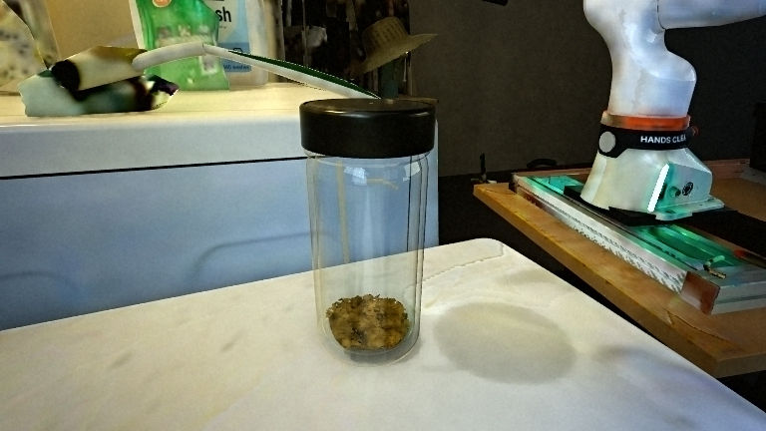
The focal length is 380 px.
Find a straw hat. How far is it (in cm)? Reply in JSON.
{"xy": [384, 39], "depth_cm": 142.8}
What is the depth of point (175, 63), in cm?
54.6
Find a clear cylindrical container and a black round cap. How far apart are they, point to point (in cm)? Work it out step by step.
Clear cylindrical container: pixel (385, 226), depth: about 13.3 cm
Black round cap: pixel (414, 123), depth: about 12.3 cm
Offset in the image plane: about 3.5 cm
Depth offset = 13.3 - 12.3 = 1.0 cm
Distance = sqrt(offset in the image plane^2 + depth offset^2) = sqrt(3.5^2 + 1.0^2) = 3.6 cm
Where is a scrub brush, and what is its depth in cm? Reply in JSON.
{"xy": [81, 81], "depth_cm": 26.5}
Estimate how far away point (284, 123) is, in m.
0.296
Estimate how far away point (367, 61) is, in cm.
145.7
